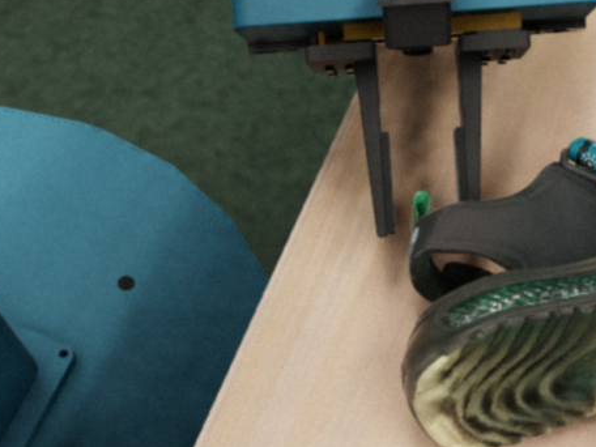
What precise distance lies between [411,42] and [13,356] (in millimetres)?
431

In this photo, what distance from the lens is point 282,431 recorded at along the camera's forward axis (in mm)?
367

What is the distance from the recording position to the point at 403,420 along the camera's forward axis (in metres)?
0.368

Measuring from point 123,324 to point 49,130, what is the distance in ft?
0.646

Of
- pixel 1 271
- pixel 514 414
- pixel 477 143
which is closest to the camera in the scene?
pixel 514 414

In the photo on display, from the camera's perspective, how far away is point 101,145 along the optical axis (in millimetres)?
822

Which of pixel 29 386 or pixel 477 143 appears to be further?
pixel 29 386

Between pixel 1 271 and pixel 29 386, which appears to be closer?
pixel 29 386

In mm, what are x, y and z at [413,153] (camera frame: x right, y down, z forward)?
(53, -32, 430)

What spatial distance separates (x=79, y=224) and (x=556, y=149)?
0.465 meters

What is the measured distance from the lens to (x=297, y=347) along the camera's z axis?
384 millimetres

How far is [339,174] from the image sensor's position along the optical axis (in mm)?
425

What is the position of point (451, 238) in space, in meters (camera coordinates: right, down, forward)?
(0.058, 0.006, 0.355)

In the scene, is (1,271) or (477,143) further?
(1,271)

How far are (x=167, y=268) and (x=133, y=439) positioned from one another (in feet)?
0.462

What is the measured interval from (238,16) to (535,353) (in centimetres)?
17.0

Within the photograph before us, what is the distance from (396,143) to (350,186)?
1.24 inches

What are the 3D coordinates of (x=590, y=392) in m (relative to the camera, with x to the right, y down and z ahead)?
(0.111, 0.064, 0.350)

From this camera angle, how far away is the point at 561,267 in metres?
0.338

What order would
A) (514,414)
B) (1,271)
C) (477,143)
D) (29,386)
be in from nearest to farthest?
(514,414), (477,143), (29,386), (1,271)

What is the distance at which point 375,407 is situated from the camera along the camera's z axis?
1.218 feet

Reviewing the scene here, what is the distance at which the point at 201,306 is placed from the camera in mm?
748

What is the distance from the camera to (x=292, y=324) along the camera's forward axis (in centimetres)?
38.9
